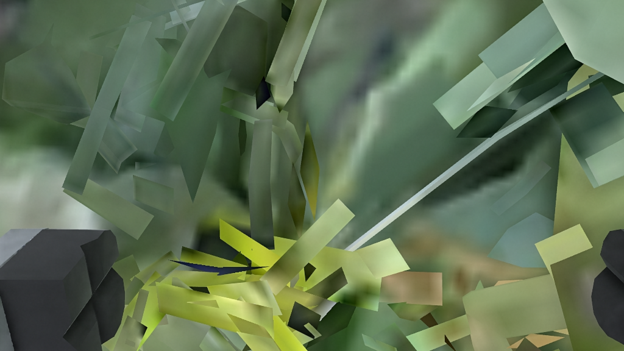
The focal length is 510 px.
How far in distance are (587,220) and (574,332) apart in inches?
1.04

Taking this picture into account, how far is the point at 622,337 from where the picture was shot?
79 millimetres

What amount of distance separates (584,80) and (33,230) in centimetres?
12.7

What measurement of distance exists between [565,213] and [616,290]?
0.159ft

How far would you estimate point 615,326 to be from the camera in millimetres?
79

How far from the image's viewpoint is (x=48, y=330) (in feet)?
0.219

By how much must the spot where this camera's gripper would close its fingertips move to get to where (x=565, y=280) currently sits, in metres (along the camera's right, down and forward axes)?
(0.053, 0.010, 0.037)

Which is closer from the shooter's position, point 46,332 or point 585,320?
point 46,332

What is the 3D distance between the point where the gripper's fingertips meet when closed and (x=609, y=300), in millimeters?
40

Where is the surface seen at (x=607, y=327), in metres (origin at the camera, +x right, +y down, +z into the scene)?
(0.047, 0.024, 0.081)

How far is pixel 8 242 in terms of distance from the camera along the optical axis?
73mm

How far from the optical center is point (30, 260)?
0.068 m

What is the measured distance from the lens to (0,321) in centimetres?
6.5

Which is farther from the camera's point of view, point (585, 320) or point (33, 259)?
point (585, 320)

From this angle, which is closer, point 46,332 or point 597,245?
point 46,332

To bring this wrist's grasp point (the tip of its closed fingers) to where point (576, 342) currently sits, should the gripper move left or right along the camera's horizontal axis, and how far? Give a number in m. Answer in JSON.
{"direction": "right", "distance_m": 0.053}

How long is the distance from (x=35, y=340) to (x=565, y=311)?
0.110 metres

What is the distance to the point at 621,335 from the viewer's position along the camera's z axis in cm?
7.9

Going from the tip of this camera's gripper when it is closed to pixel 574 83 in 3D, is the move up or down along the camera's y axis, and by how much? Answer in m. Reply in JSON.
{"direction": "up", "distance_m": 0.038}

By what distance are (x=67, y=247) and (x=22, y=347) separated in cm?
1.4

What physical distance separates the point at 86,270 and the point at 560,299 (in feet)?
0.344

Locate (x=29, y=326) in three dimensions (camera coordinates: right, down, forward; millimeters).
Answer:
(-37, 20, 66)

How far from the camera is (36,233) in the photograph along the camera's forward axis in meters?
0.076

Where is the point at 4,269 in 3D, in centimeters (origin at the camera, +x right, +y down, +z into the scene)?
(-4.0, 1.2, 6.6)

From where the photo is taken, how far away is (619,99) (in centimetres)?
12.3
